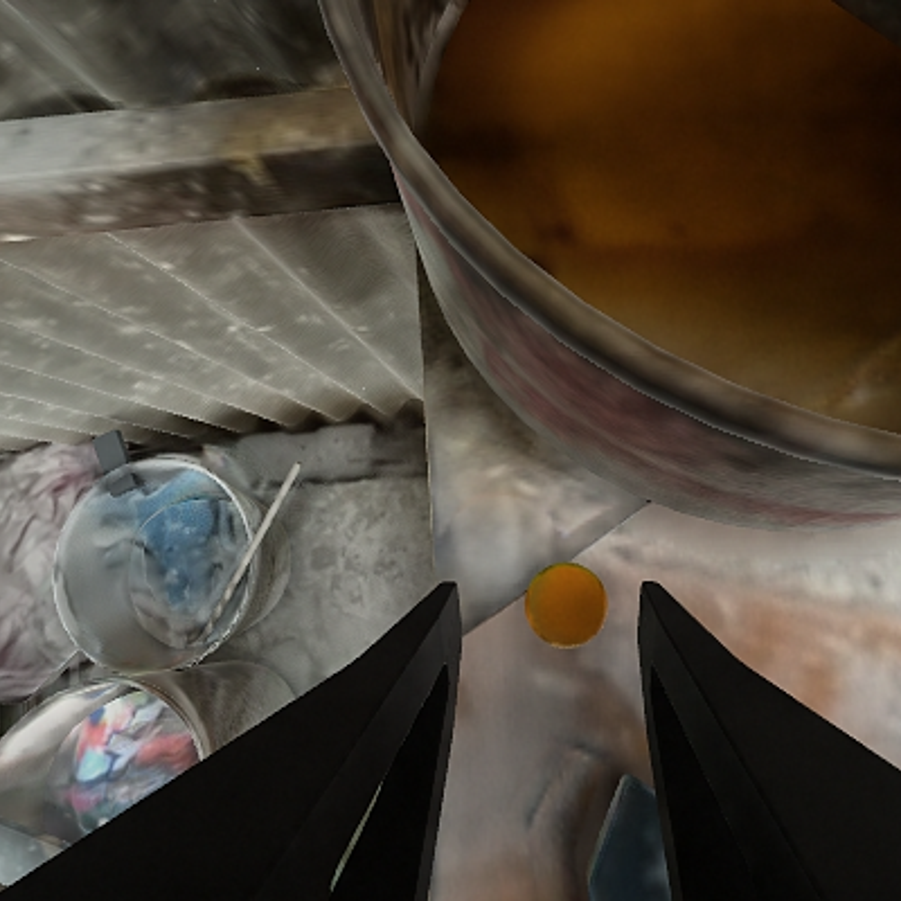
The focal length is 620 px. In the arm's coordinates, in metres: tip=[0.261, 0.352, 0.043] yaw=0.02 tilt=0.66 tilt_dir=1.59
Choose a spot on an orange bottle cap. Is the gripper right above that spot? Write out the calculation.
Orange bottle cap: pixel (559, 618)
Where the gripper would land: (550, 602)
Error right in the picture ≈ 0.002 m
Error up in the picture ≈ -0.003 m
Picture right, in the arm's axes = (cos(yaw), sin(yaw)) = (cos(0.02), sin(0.02)) = (1.000, 0.020)
Picture up, in the arm's axes = (-sin(yaw), cos(yaw)) = (-0.020, 1.000)
Move = error right * picture right + error up * picture up = 0.002 * (1.000, 0.020) + (-0.003) * (-0.020, 1.000) = (0.002, -0.003) m
Target = tip + move = (0.261, 0.352) + (0.002, -0.003) = (0.263, 0.349) m
Length of the move = sqrt(0.002^2 + (-0.003)^2) = 0.004 m
Lined up (within 0.02 m)? 0.004 < 0.02, so yes
